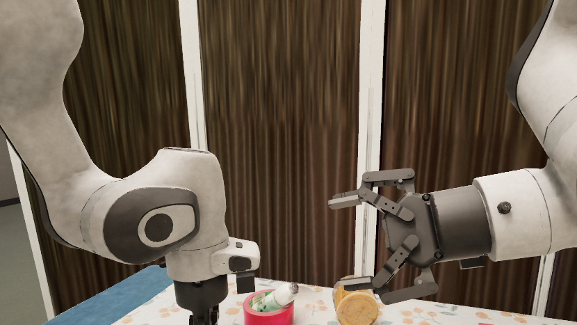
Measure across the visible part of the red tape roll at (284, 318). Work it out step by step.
Actual size ≈ 9.7 cm
Opposite edges: (243, 314), (293, 311)
Size in pixels = √((293 − 243)² + (314 − 311)²) = 50 px
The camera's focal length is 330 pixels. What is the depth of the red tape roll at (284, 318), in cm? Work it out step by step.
Distance = focal length × actual size ÷ size in pixels = 330 × 9.7 ÷ 50 = 64.0 cm
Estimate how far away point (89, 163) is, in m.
0.42
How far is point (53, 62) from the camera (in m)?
0.30
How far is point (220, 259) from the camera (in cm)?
45.6
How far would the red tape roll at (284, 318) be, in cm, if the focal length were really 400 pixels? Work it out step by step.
Distance = focal length × actual size ÷ size in pixels = 400 × 9.7 ÷ 50 = 77.6 cm
